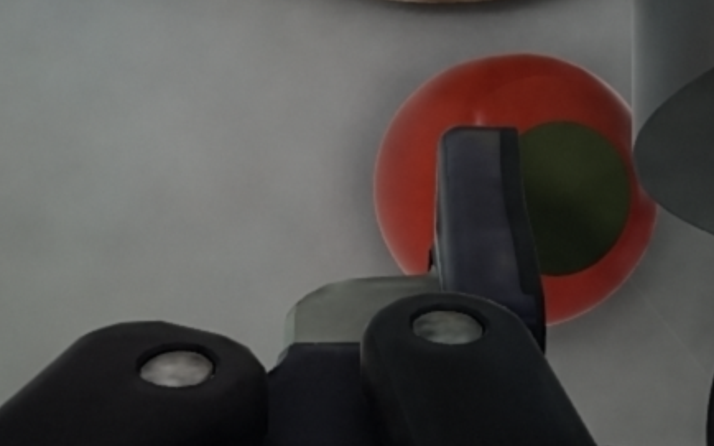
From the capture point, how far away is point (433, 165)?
14.30 inches

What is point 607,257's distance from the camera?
37.5cm

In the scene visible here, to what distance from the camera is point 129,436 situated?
0.377 ft

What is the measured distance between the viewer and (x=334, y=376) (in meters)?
0.132

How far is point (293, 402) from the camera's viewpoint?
0.129 m

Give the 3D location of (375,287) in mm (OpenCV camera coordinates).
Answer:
(1, 5, 144)

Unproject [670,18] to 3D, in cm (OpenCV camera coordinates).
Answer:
(3.1, -2.0, 18.2)

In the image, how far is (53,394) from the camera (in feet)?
0.390

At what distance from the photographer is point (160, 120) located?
381 mm

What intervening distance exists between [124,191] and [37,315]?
1.19 inches

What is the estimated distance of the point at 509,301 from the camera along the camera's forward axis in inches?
5.37

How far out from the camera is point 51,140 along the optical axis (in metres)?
0.372

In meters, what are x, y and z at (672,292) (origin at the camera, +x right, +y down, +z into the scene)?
(0.073, 0.016, 0.434)
